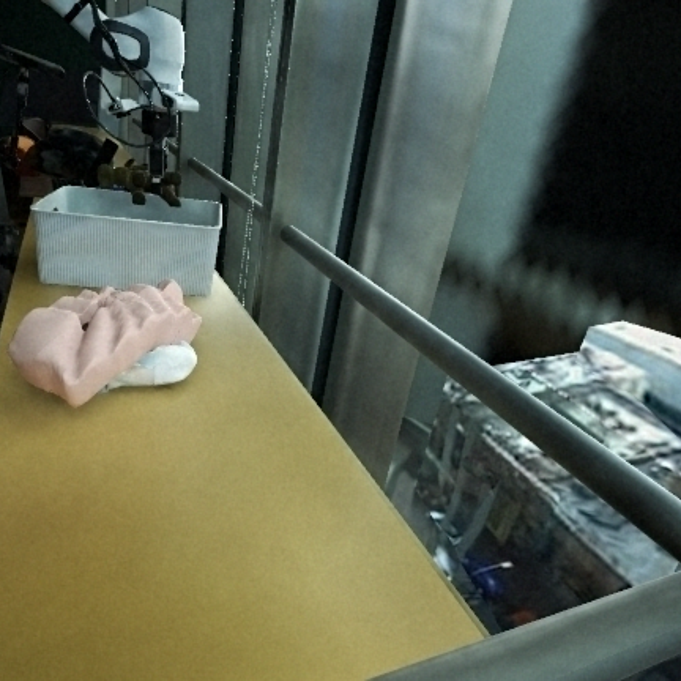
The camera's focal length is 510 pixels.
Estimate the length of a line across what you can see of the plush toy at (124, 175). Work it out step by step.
Actual size ≈ 13.2 cm
Endpoints: (101, 164), (151, 189)
Size in the image = sqrt((151 - 101)^2 + (189 - 164)^2) = 56 px
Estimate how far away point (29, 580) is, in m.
0.458
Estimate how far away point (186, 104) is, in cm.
103.9
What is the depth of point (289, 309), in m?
1.171
